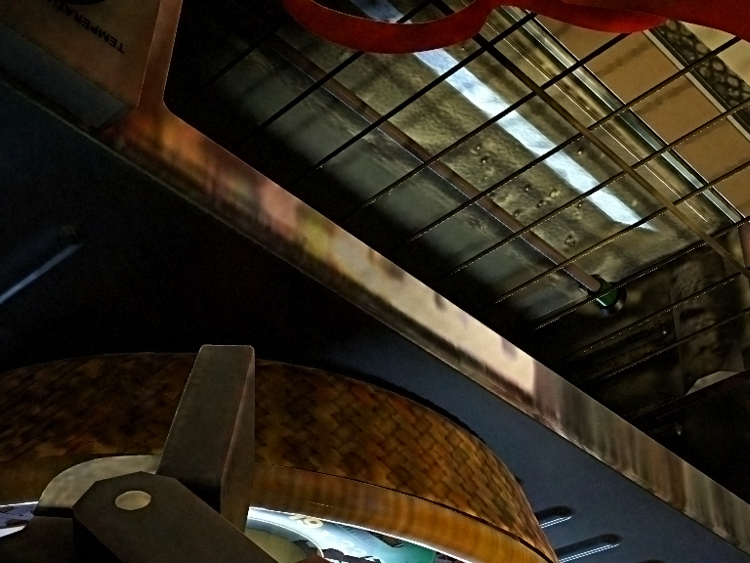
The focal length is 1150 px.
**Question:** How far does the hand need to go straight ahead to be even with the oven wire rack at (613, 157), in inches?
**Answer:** approx. 9.7 in

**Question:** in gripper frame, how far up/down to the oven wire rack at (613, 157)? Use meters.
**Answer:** down by 0.034 m

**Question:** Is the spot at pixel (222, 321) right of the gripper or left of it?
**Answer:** left

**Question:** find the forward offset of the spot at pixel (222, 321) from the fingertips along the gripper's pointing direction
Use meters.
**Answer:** approx. 0.129 m

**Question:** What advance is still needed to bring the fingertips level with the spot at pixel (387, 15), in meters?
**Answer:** approx. 0.312 m

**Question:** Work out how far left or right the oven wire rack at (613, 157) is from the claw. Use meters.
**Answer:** right by 0.063 m

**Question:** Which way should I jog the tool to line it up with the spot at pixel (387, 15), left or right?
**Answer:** left

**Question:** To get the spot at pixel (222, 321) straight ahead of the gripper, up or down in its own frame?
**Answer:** down

